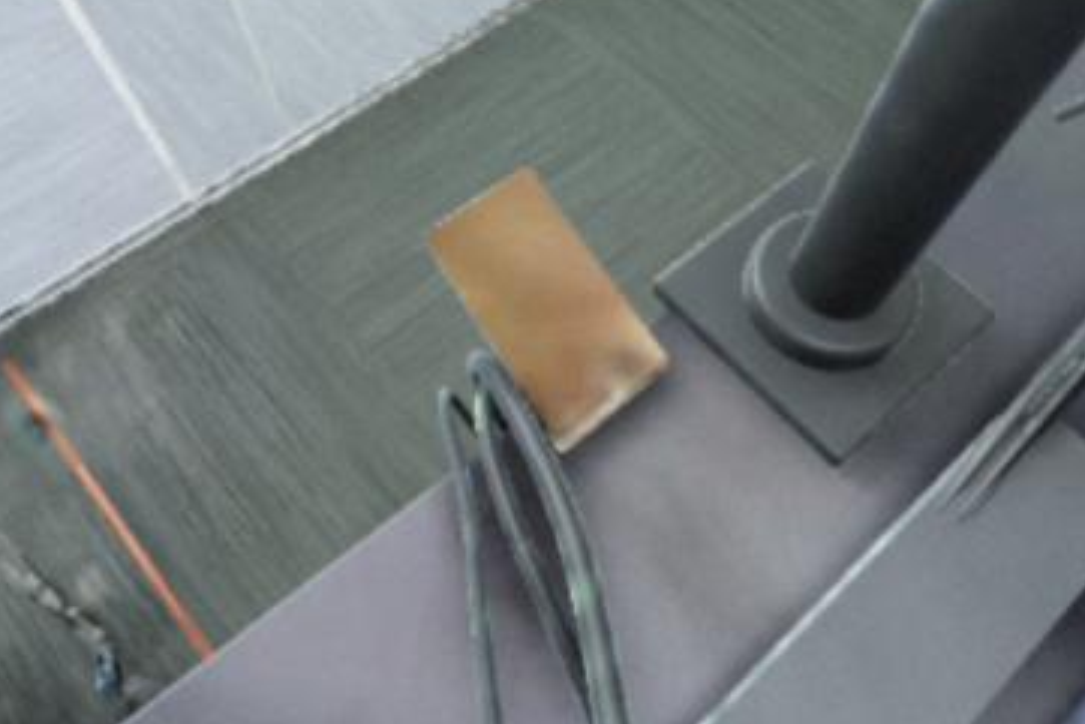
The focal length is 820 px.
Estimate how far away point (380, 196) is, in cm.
123.4
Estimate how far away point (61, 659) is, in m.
0.946
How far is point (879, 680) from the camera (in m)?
0.179
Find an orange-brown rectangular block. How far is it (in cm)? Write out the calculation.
Position in the image: (569, 362)
Opposite edges: (490, 345), (601, 267)
Apparent size = √((601 - 490)² + (345 - 267)²) = 136 px
Real size ≈ 4.0 cm
Depth = focal length · real size / apparent size = 820 · 4.0 / 136 = 24.1 cm
